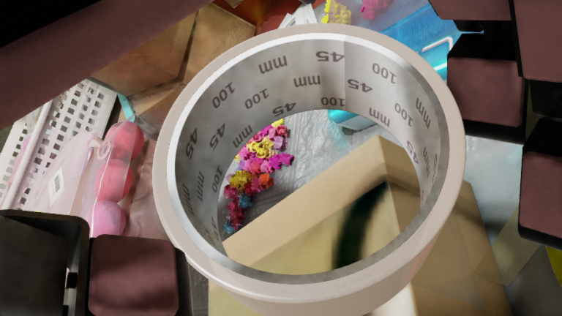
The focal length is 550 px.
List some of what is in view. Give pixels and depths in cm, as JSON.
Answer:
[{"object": "whitish tape roll", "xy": [255, 95], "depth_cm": 20.0}]

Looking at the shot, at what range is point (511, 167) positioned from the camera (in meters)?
0.32

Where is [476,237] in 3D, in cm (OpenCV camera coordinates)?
(10.6, 4.3, 30.1)

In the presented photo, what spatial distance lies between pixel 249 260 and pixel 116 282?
0.700 ft

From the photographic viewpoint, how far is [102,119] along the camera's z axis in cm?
71.9

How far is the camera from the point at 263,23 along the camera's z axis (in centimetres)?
63.3

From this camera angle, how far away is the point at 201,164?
0.620 feet

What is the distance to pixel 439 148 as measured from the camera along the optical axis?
157mm

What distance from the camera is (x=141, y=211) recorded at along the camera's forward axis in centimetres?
58.6

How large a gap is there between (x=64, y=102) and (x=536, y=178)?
2.120 feet

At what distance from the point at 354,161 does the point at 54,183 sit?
40.3 centimetres

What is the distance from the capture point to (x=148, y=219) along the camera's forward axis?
1.937 ft

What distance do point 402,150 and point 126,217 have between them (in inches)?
14.54

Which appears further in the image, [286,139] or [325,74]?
[286,139]

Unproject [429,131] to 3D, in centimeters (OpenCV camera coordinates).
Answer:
(4.6, -0.8, 17.0)

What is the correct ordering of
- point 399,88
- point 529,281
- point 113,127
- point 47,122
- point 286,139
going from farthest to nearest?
point 47,122, point 113,127, point 286,139, point 529,281, point 399,88

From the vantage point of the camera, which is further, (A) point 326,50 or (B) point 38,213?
(A) point 326,50

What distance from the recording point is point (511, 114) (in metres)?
0.16
